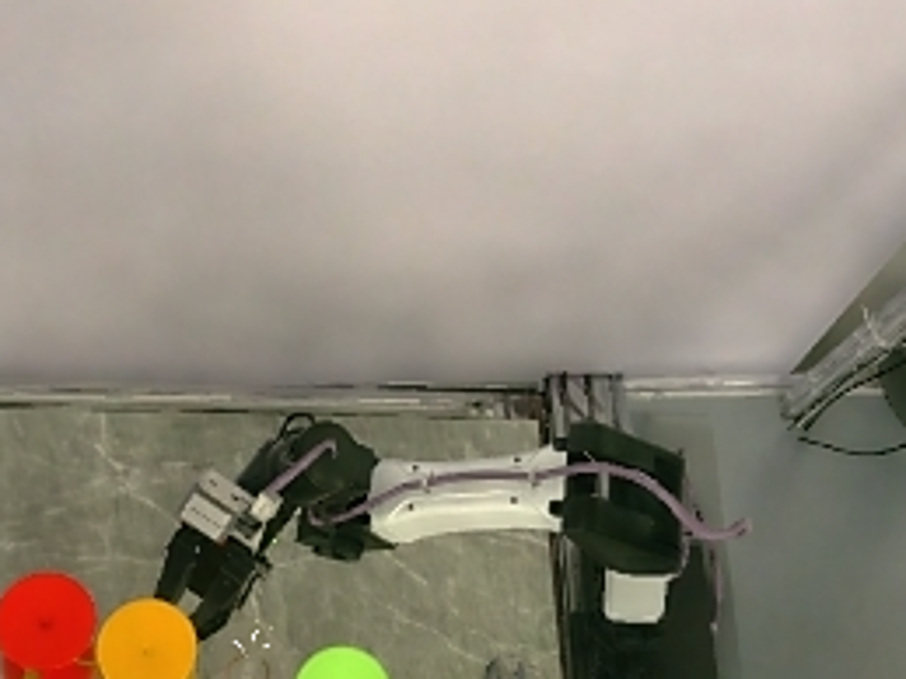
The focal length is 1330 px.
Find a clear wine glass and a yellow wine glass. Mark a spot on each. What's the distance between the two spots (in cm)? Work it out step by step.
Clear wine glass: at (250, 649), depth ≈ 102.3 cm
Yellow wine glass: at (148, 652), depth ≈ 101.6 cm
Offset in the image plane ≈ 7.7 cm
Depth offset = 102.3 - 101.6 = 0.7 cm
Total distance = √(offset in the image plane² + depth offset²) = √(7.7² + 0.7²) = 7.7 cm
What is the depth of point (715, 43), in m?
1.023
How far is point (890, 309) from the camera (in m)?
1.338
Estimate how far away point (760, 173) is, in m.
1.201
